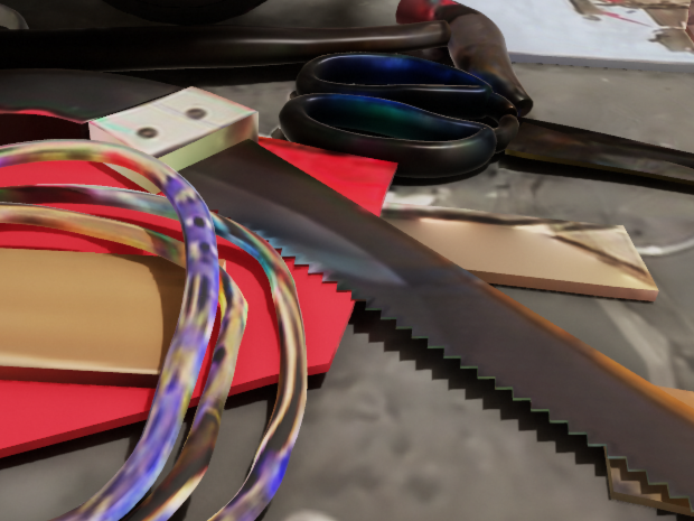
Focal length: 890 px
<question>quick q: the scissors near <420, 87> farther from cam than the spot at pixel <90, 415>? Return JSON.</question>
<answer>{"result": true}</answer>
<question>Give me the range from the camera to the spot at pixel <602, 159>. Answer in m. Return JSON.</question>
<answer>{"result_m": 0.430}</answer>
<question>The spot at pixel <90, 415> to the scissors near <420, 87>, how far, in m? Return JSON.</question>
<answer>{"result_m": 0.248}</answer>
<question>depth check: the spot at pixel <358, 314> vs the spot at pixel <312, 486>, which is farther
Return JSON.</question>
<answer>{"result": "spot at pixel <358, 314>"}</answer>
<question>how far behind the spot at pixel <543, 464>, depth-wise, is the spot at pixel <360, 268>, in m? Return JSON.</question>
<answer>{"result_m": 0.054}</answer>
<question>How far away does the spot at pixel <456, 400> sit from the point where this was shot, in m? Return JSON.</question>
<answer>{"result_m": 0.314}</answer>
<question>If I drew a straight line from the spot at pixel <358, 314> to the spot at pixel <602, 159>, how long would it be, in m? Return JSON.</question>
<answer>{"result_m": 0.160}</answer>
